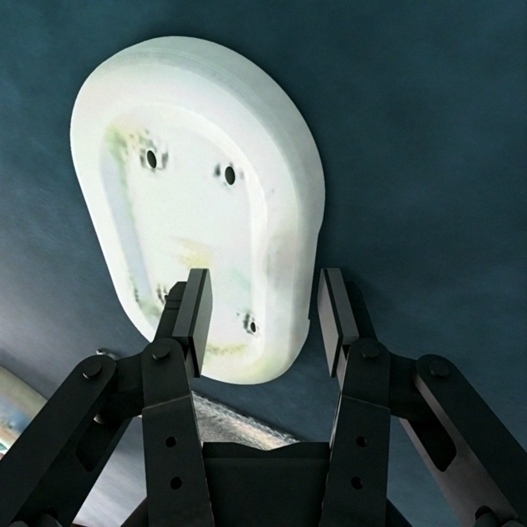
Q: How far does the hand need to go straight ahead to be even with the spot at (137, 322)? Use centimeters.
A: 3.0
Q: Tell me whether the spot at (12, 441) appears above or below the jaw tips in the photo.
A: below
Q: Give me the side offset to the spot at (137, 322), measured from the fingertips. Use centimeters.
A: left: 7.1
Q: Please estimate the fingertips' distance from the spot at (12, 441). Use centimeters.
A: 39.7
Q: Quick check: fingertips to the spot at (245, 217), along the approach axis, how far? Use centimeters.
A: 1.0
